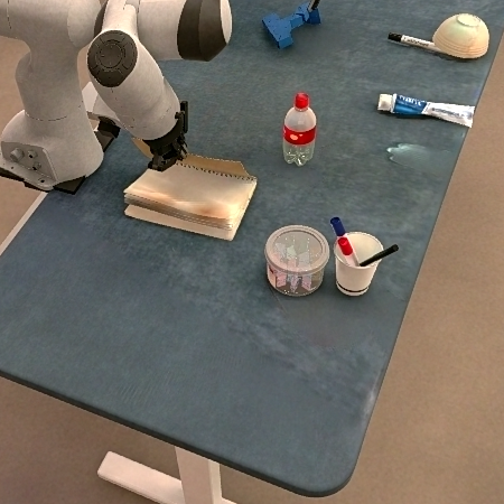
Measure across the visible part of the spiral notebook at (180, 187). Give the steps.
True span ≈ 20.9 cm
Edge pixels: (139, 178), (248, 204)
Apparent span = √((248 − 139)² + (204 − 178)²) = 112 px
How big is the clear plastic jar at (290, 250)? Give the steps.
True span ≈ 9.9 cm
Edge pixels: (264, 250), (329, 250)
Apparent span = 329 − 264 = 65 px
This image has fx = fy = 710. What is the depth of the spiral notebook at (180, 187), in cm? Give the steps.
Depth = focal length × true span ÷ apparent span = 710 × 20.9 ÷ 112 = 132.5 cm
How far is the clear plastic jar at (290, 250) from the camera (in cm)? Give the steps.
Depth = focal length × true span ÷ apparent span = 710 × 9.9 ÷ 65 = 108.1 cm
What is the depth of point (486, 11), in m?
1.59
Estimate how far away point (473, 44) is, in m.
1.45
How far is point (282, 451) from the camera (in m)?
0.97
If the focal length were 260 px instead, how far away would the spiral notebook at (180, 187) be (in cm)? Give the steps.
Depth = focal length × true span ÷ apparent span = 260 × 20.9 ÷ 112 = 48.5 cm
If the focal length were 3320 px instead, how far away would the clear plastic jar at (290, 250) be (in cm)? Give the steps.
Depth = focal length × true span ÷ apparent span = 3320 × 9.9 ÷ 65 = 505.7 cm
